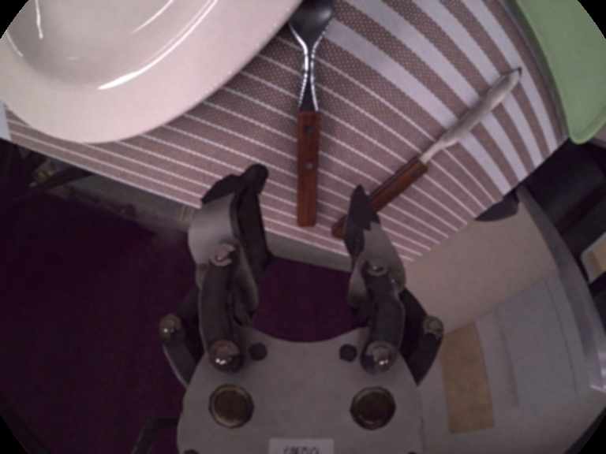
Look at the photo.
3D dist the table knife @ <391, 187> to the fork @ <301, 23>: 0.121 meters.
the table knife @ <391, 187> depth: 0.165 meters.
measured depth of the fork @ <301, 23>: 0.088 meters.
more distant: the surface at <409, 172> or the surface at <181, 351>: The surface at <409, 172>.
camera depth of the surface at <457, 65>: 0.101 meters.
